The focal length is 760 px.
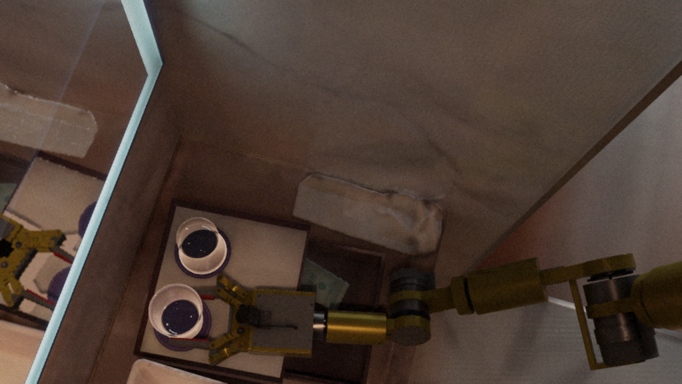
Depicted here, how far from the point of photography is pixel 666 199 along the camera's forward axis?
219.3 centimetres

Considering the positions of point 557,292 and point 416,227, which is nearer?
point 416,227

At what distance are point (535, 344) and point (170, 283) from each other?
1.181 m

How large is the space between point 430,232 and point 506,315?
2.715 ft

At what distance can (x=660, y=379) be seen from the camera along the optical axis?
79.64 inches

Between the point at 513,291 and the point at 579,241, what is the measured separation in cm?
113.4

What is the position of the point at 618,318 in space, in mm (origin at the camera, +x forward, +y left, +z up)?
(1020, -374, -170)

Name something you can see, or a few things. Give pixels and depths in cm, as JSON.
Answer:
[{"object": "clear cup", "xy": [166, 309], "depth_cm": 113.5}, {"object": "coaster", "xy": [225, 239], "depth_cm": 121.5}]

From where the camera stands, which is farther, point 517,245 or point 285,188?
point 517,245

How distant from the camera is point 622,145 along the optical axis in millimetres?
2239

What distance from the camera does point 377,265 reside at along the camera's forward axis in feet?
4.282

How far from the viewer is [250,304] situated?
1.130m

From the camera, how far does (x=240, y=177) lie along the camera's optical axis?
1.355 m

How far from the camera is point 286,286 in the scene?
120.1cm

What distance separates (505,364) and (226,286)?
1086 mm

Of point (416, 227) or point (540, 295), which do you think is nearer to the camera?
point (540, 295)

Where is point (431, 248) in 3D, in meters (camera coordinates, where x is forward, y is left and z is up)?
(1.316, -0.158, -0.098)

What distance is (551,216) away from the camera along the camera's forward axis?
2.150 metres
